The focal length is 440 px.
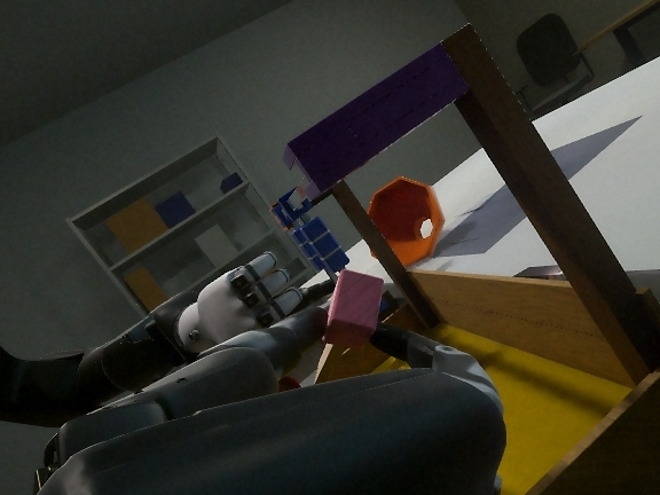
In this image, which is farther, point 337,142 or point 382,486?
point 337,142

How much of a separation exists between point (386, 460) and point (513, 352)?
12.11 inches

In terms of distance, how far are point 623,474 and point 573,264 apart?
91 mm

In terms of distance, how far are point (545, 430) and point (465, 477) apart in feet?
0.668

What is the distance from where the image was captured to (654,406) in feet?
0.607

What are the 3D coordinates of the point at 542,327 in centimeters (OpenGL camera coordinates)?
(13.9, -5.2, -28.4)

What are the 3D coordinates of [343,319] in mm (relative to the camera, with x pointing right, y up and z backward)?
(5, -25, -158)

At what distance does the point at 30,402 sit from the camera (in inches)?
22.25

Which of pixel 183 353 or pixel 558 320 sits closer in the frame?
pixel 558 320

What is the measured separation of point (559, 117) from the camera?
876 millimetres

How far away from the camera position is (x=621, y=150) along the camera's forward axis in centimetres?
44.2

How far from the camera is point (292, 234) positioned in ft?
1.437

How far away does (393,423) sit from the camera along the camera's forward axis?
0.253 ft

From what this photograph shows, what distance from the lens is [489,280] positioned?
1.013ft

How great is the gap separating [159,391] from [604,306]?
18.5 centimetres

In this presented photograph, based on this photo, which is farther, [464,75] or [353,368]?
[353,368]

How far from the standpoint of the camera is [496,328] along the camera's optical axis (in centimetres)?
35.4

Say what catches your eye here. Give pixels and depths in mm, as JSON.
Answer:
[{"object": "wooden bar", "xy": [345, 321], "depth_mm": 158}, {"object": "shallow wooden box", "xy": [617, 401], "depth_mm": 236}]
